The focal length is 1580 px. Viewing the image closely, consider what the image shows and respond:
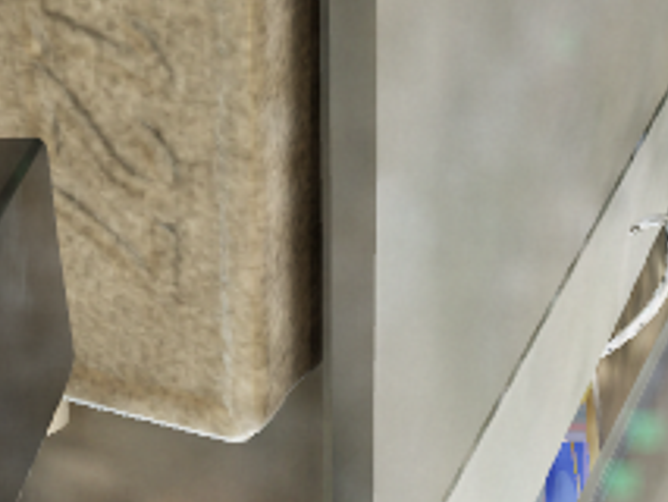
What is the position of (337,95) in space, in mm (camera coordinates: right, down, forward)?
(0, -22, 229)

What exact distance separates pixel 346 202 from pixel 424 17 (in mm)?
294

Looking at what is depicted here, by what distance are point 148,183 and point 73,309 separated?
27mm

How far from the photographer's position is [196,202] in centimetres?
22.5

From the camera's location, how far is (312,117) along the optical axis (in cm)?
23.2

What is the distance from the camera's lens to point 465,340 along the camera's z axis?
64.1 centimetres

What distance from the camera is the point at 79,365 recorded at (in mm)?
247

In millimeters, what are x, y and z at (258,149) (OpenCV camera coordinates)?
(-10, -14, 217)

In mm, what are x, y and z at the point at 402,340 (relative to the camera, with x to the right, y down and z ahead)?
(24, 31, 557)

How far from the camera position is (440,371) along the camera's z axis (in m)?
0.612

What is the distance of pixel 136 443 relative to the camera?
0.289 metres

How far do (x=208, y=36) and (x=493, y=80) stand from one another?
417 millimetres

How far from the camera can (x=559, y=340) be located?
840mm

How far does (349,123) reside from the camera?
0.234 meters

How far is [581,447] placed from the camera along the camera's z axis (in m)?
1.009
